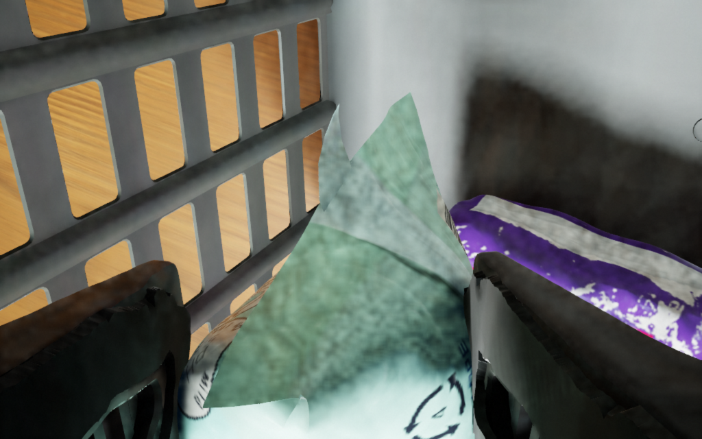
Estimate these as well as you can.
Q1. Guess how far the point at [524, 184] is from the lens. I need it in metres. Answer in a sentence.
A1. The point at [524, 184] sits about 0.222 m away.

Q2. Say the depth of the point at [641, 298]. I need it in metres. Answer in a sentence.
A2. The depth is 0.168 m.

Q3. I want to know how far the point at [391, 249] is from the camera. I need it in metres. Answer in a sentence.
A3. I'd estimate 0.077 m.

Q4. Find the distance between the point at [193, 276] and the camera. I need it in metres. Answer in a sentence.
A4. I'd say 0.341 m.

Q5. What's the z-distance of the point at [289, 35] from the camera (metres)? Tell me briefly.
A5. 0.192 m.

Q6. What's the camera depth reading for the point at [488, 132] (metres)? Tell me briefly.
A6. Roughly 0.220 m from the viewpoint.

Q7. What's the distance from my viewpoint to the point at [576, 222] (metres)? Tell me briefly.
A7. Roughly 0.192 m.

